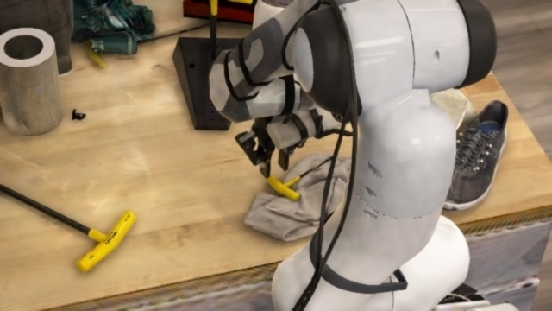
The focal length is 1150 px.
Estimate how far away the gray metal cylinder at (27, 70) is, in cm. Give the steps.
Actual span: about 18.2 cm
Endpoints: (22, 27), (35, 136)
Span in pixels = sqrt((35 - 22)^2 + (136 - 27)^2) = 110 px
Distance from the camera = focal length * actual span / span in pixels = 1150 * 18.2 / 110 = 190.3 cm
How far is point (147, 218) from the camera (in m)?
1.823
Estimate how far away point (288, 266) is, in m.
1.370
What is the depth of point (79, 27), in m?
2.107
